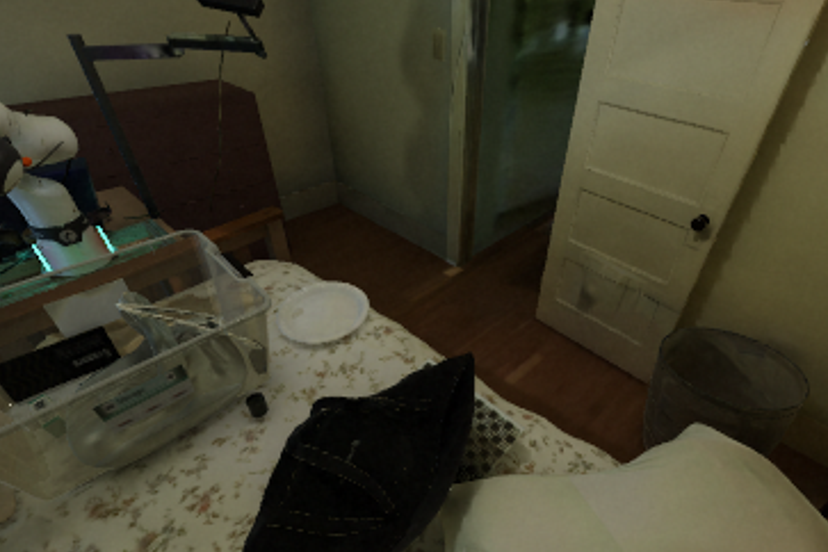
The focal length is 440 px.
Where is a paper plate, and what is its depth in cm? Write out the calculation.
Pixel: (315, 322)
Edges: (276, 313), (367, 313)
Apparent span = 367 − 276 = 91 px
Real span ≈ 25.2 cm
Depth = focal length × real span / apparent span = 440 × 25.2 / 91 = 121.8 cm
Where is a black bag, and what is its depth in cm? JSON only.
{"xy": [338, 496], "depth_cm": 74.1}
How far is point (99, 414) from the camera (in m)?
0.783
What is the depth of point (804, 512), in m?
0.676
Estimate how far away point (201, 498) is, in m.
0.853
